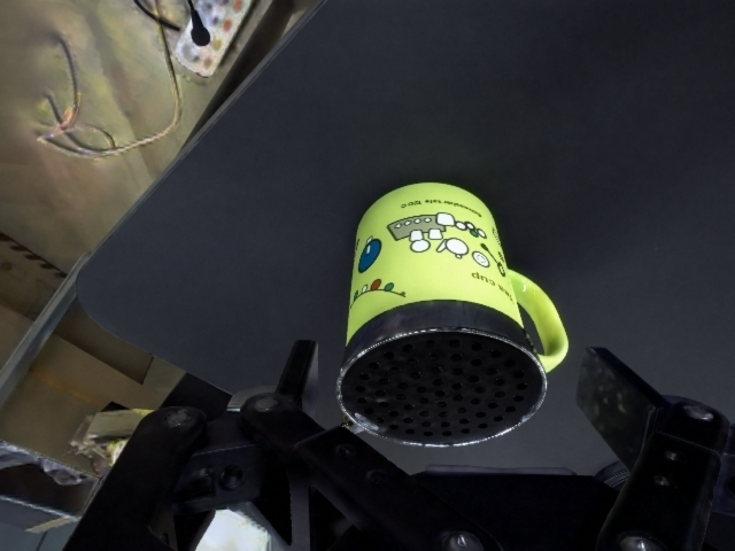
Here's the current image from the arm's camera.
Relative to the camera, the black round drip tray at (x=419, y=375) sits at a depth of 20.0 cm.
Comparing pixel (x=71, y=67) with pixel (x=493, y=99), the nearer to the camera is pixel (x=493, y=99).
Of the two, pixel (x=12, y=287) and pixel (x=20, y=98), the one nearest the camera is pixel (x=20, y=98).
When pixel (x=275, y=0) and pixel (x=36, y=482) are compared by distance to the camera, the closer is pixel (x=275, y=0).
